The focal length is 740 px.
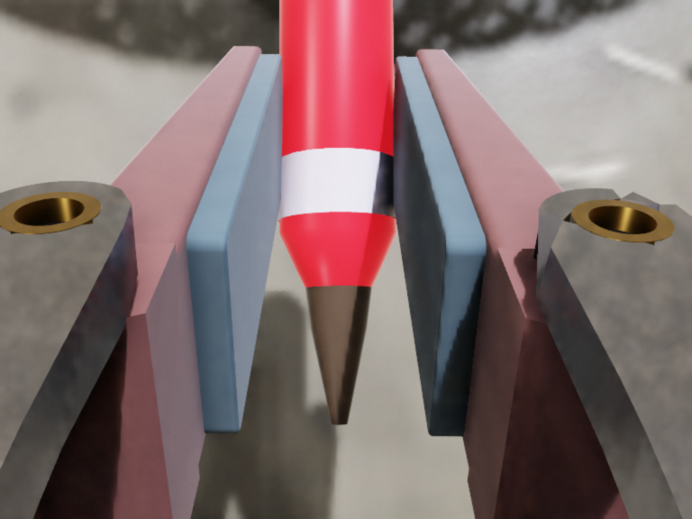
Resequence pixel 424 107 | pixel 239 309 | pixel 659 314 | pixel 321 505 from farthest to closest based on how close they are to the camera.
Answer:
pixel 321 505 → pixel 424 107 → pixel 239 309 → pixel 659 314

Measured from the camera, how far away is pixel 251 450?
18.6 centimetres

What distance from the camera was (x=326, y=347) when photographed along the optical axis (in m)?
0.107

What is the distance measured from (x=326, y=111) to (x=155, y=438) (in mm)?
66

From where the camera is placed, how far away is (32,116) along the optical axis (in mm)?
194

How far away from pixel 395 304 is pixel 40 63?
11.3cm

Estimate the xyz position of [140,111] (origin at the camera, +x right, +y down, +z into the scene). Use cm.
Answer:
(-5.4, -3.9, 19.4)

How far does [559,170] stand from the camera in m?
0.190

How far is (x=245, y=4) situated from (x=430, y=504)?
5.40 inches

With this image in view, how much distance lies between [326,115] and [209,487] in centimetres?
11.6

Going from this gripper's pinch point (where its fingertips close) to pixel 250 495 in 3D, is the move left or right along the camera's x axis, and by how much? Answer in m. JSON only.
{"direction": "left", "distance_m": 0.023}

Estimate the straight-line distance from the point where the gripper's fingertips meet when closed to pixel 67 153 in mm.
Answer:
110

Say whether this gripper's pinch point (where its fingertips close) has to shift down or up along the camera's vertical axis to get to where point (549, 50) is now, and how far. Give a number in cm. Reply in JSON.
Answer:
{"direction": "up", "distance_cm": 3.5}

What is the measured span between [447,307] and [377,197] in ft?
0.160

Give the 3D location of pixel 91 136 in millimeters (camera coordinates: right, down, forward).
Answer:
(-67, -32, 193)

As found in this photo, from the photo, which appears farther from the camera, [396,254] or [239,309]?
[396,254]

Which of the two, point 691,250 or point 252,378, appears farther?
point 252,378

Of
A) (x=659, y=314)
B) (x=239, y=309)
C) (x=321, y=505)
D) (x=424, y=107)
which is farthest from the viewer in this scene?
(x=321, y=505)

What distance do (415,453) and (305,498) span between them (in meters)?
0.030

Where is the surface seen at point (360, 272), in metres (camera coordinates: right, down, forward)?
(0.002, 0.002, 0.106)

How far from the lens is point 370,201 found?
10.4 cm

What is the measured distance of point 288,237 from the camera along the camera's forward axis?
0.107 meters

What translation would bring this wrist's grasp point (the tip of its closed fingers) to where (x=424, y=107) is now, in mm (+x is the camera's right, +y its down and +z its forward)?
(10, 3, -25)

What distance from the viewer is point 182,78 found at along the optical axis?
0.638 ft

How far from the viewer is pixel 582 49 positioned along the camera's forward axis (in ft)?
0.633

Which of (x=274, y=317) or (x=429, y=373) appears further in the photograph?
(x=274, y=317)

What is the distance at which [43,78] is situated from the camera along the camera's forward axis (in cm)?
19.5
